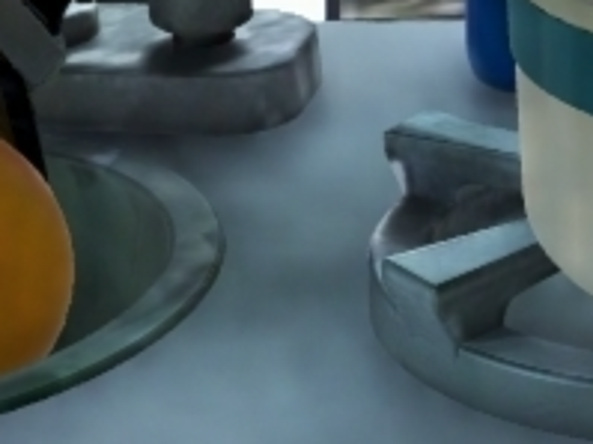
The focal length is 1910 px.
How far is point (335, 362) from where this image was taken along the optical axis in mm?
386

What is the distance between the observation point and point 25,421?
372mm

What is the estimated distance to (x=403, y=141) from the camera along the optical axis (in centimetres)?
42.8

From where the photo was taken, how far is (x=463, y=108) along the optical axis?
515mm

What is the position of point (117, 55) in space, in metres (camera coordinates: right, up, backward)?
(-0.048, 0.045, -0.521)

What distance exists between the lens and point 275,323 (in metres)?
0.404

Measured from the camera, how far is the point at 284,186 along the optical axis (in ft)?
1.551

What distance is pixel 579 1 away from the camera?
31.2 centimetres

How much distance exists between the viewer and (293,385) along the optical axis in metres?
0.378

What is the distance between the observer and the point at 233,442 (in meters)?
0.359
